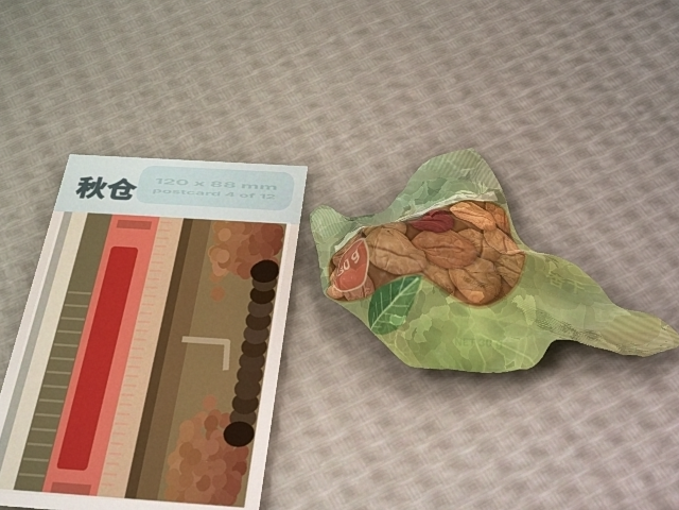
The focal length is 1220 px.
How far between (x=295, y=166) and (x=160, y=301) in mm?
73

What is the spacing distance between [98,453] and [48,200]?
0.361ft

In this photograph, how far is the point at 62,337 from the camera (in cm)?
41.4

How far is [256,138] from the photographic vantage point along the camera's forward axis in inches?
18.25

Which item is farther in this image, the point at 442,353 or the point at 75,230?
the point at 75,230

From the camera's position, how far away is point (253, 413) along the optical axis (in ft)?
1.291

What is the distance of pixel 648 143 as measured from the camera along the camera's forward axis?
451 mm

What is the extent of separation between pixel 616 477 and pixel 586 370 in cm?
3.8

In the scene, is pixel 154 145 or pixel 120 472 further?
pixel 154 145

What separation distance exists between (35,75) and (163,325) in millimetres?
137

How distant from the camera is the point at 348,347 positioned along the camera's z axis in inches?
16.15

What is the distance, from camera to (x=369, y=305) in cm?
39.5

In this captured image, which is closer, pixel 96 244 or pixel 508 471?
pixel 508 471

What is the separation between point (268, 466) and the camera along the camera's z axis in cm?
38.8

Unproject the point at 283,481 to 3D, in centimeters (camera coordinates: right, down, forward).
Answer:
(-1.8, 7.2, 38.5)

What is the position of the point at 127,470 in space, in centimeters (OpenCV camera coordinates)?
(-6.7, 6.8, 38.5)

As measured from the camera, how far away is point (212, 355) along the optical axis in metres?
0.406
